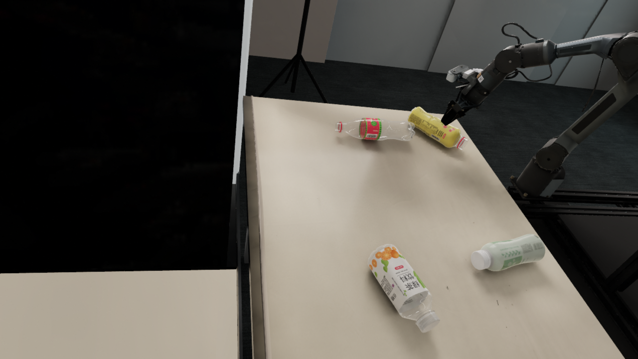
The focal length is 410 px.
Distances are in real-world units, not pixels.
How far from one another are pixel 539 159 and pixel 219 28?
0.868 m

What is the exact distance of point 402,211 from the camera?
100.3 centimetres

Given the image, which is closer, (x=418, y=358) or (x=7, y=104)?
(x=418, y=358)

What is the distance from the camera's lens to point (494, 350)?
766mm

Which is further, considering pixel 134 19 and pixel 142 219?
pixel 142 219

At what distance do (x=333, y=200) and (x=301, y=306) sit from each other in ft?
0.991

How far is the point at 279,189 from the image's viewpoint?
980mm

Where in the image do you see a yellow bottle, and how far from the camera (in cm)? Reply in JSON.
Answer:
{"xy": [453, 137], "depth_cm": 121.4}

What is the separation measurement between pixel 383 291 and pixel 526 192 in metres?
0.553

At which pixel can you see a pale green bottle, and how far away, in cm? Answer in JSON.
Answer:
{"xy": [497, 258], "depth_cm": 87.2}

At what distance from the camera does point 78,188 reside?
1.294 m

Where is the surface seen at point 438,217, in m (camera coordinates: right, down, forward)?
(0.294, 0.093, 1.012)

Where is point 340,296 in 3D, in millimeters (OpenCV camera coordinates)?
(41, 224, 789)

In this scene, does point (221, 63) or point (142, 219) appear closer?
point (221, 63)

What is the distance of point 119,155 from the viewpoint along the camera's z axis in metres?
1.236

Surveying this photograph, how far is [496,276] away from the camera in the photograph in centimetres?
90.3

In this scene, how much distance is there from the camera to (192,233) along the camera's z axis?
59.62 inches

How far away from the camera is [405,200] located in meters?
1.036

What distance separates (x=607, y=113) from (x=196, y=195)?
1179 mm
